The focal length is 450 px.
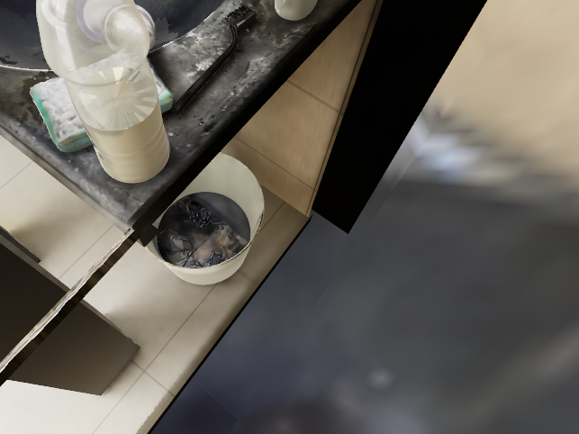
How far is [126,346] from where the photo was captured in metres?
1.059

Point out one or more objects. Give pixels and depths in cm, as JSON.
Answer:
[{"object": "black scrub brush", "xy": [246, 18], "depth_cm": 50.4}, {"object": "off-white bucket", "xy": [239, 188], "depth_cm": 121.2}, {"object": "translucent detergent bottle", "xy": [94, 48], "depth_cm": 26.0}]

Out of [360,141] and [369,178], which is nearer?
[360,141]

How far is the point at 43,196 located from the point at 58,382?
67.7 centimetres

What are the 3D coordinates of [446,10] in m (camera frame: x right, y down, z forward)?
(0.221, -0.294, 0.629)

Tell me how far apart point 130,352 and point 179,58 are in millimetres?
852

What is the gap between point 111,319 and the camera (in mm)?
1195

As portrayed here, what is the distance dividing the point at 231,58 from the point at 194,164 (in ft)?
0.474

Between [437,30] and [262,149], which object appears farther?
[262,149]

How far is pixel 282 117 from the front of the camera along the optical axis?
1034mm

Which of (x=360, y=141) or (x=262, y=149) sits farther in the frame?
(x=262, y=149)

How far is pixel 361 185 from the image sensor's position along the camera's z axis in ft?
3.649

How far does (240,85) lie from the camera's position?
0.472m

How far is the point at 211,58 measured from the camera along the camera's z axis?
492mm

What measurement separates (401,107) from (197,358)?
79.9cm

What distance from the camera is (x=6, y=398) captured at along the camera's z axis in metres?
1.098

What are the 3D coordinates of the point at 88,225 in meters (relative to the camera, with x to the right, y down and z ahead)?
(-0.589, 0.023, 1.287)

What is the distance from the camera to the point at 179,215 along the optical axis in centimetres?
125.6
